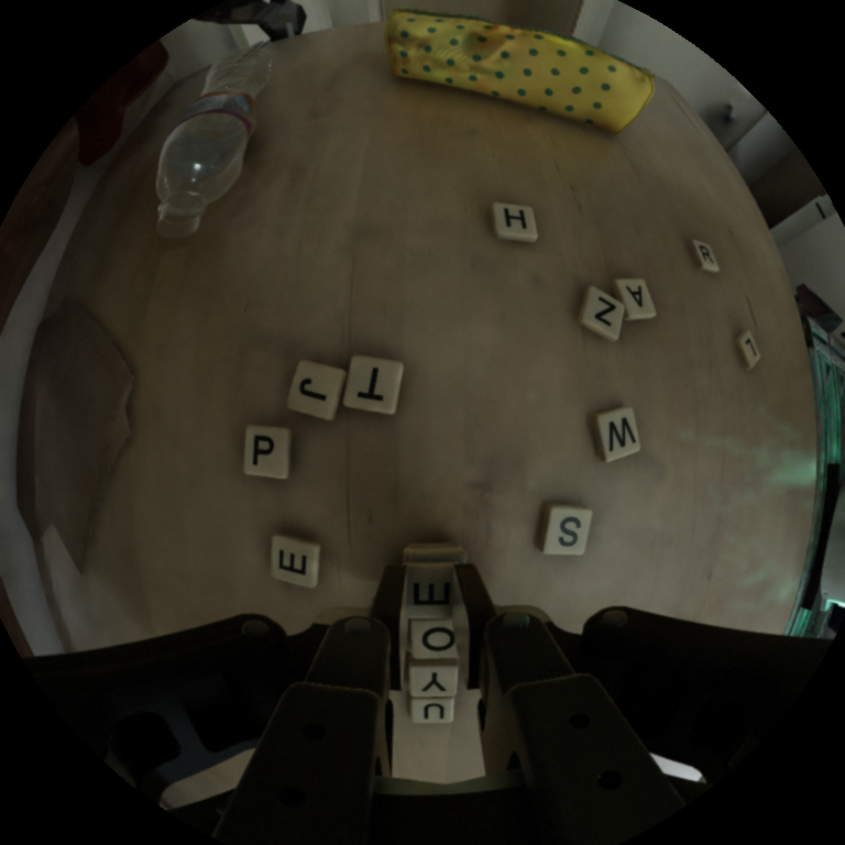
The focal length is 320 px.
Input: For the next grasp on the brown paper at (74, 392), shift left or shift right?
Output: left
Input: How long is a straight line from the fingertips to the letter tile at (639, 307) in cm?
Output: 14.3 cm
Input: From the fingertips, how far forward (along the gripper axis) is the brown paper in cm?
Output: 1.6 cm
Input: My hand camera: how far up or down to the brown paper from my aim in cm?
Output: 7.5 cm up
